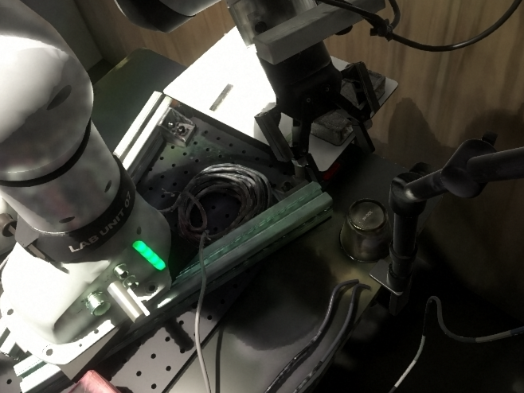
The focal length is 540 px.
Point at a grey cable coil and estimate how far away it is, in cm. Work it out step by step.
Location: (187, 229)
Opposite edges: (177, 221), (267, 179)
Size in the image = sqrt((267 - 177)^2 + (221 - 179)^2) = 99 px
Real size ≈ 13.6 cm
Depth = focal length * real size / size in the image = 540 * 13.6 / 99 = 74.2 cm
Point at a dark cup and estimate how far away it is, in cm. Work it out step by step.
Location: (374, 242)
Opposite edges: (360, 262), (373, 199)
Size in the image = sqrt((373 - 360)^2 + (262 - 199)^2) = 64 px
Real size ≈ 8.4 cm
Depth = focal length * real size / size in the image = 540 * 8.4 / 64 = 70.9 cm
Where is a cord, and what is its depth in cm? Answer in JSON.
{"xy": [276, 379], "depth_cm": 60.8}
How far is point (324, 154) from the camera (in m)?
0.726
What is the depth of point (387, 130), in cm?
117.0
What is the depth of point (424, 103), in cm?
102.7
